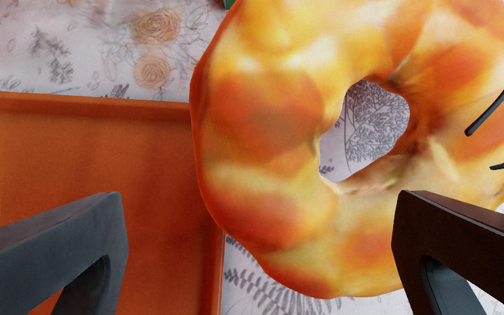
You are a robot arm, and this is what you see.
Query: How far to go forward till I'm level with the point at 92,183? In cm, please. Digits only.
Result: 16.7
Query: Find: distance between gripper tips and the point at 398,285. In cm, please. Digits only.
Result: 6.9
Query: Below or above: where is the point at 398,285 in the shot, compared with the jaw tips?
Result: Below.
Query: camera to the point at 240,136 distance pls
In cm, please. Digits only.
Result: 10.5
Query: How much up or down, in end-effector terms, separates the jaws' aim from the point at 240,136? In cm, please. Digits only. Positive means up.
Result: +0.6
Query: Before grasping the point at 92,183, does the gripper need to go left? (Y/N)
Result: Y.
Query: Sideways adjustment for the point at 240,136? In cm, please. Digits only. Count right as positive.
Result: -0.5
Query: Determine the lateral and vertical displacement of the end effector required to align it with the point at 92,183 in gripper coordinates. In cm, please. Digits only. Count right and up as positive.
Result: -10.7, -9.1
